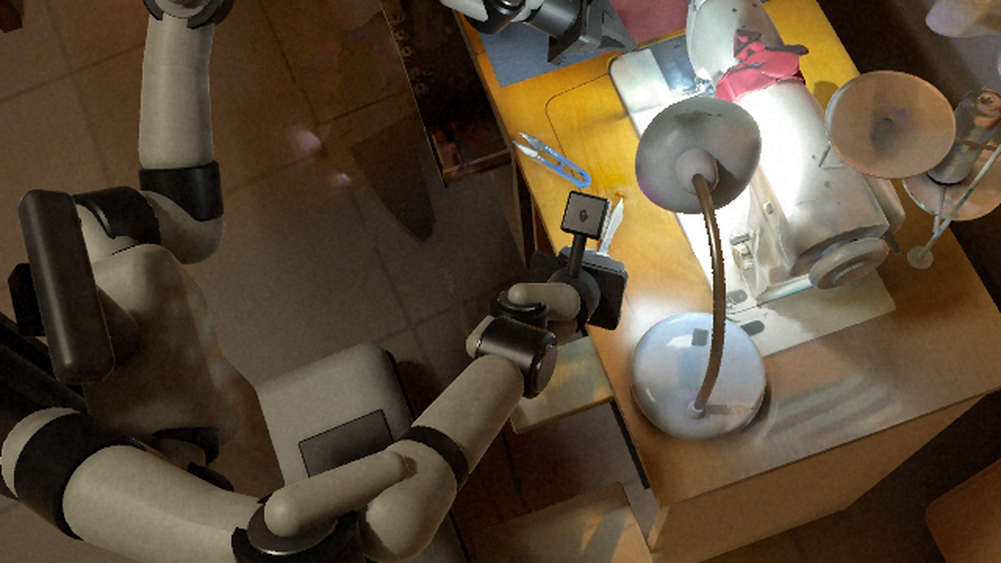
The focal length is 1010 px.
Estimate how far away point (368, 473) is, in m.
0.726
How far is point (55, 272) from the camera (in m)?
0.819
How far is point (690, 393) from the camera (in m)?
1.062
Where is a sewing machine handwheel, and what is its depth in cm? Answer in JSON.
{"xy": [840, 258], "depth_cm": 94.0}
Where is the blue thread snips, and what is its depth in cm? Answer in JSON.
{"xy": [541, 146], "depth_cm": 122.1}
